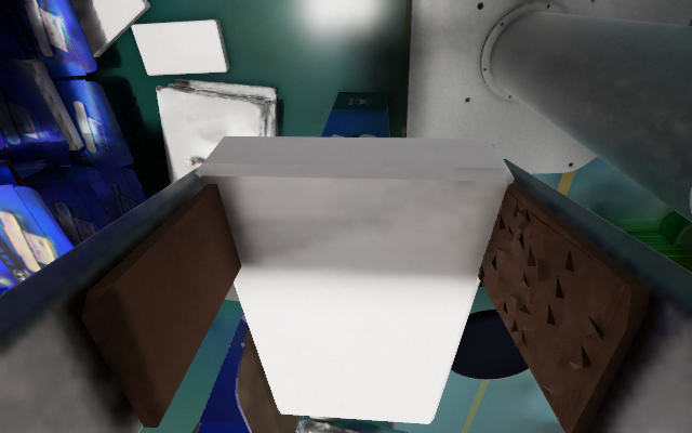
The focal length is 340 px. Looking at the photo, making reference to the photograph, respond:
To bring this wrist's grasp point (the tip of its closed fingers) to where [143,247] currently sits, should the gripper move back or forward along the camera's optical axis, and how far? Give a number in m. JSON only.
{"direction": "back", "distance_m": 0.039}

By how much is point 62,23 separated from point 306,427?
1.046m

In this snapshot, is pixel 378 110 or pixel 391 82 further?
pixel 391 82

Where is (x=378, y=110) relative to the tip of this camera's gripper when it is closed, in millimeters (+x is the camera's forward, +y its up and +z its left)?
(338, 130, -39)

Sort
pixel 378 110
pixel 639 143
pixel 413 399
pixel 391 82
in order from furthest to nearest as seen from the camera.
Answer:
1. pixel 391 82
2. pixel 378 110
3. pixel 639 143
4. pixel 413 399

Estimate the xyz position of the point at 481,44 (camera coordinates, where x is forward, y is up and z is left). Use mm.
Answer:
(734, 369, -292)

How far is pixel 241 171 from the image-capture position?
68 mm

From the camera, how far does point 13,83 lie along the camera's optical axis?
1.345 feet

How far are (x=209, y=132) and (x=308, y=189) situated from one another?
1.560 ft

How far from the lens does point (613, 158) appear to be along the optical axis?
1.235 feet

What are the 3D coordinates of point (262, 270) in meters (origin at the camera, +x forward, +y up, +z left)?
(0.086, -0.013, 0.021)

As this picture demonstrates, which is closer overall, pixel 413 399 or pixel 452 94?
pixel 413 399

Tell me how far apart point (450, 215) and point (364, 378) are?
7.4cm

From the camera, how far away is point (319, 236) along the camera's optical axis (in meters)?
0.077

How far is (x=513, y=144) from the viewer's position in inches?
33.36

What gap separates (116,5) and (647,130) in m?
0.627

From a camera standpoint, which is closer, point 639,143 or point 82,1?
point 639,143

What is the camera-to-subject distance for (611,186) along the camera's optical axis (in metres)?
1.288

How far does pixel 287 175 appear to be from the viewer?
0.222ft

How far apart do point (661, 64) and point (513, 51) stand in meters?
0.337

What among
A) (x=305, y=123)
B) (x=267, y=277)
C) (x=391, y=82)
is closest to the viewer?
(x=267, y=277)

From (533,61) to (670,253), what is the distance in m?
1.211

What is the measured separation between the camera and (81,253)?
0.139 feet

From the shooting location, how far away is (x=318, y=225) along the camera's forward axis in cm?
7.5

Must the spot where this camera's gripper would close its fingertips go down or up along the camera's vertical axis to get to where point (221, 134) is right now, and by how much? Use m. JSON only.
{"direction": "up", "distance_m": 0.116}

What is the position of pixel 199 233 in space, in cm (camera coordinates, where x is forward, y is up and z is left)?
(6.2, -0.3, 2.7)

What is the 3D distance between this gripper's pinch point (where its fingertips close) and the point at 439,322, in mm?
39
